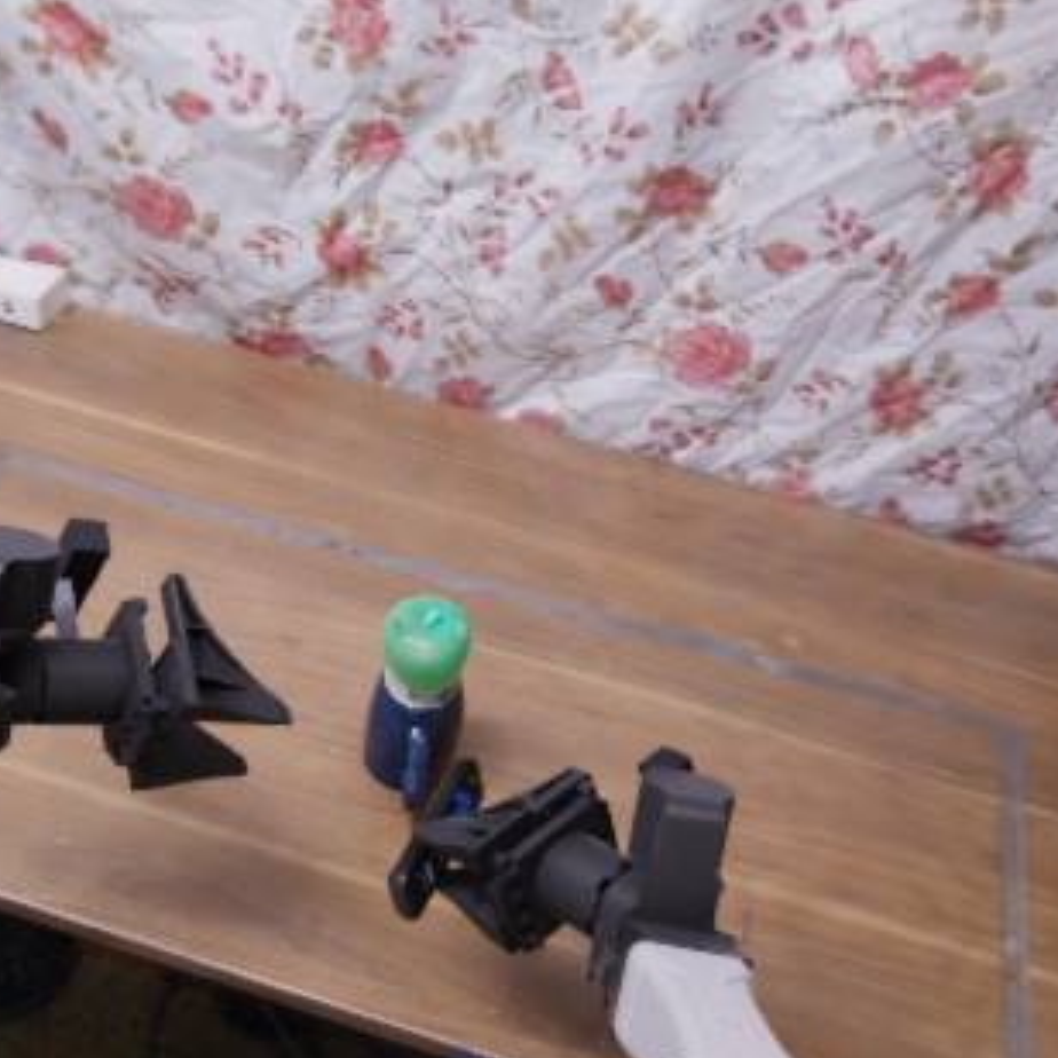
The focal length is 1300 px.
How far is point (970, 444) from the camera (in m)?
1.345
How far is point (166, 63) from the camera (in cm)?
122.3
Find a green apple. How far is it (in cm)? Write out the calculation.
Position in the image: (413, 637)
Opposite edges: (425, 594), (425, 693)
Size in the image = 693 - 594 = 99 px
Physical size ~ 7.8 cm
Distance from the camera = focal length * physical size / size in the image = 1300 * 7.8 / 99 = 102.4 cm
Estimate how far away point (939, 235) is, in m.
1.197
